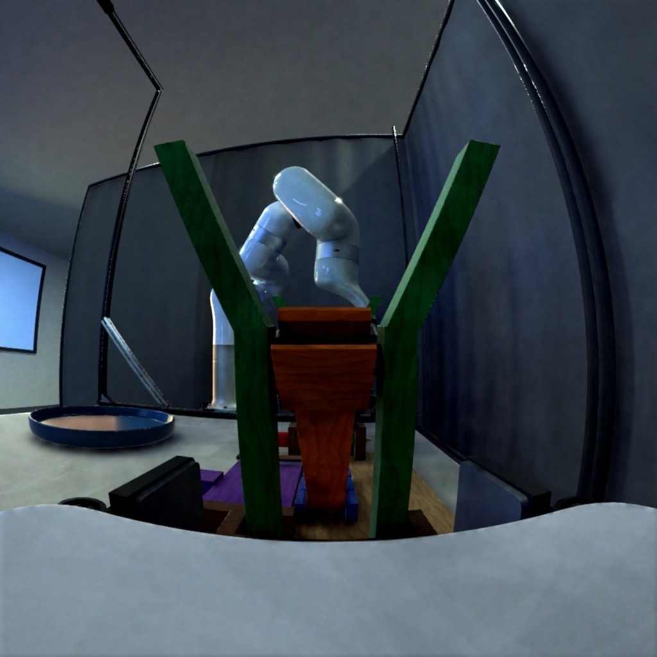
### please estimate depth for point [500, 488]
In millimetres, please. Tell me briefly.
Somewhere near 64 mm.

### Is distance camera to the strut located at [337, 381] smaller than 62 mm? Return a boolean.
False

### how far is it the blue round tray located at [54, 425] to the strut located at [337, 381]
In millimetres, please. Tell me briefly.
Approximately 519 mm.

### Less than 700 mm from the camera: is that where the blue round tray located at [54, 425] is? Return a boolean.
True

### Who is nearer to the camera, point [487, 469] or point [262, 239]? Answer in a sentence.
Point [487, 469] is closest.

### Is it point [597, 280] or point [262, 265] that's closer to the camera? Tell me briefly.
Point [597, 280], it seems.

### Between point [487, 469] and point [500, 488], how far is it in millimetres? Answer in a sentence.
That's roughly 12 mm.

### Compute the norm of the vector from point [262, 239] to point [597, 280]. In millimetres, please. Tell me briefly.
roughly 649 mm

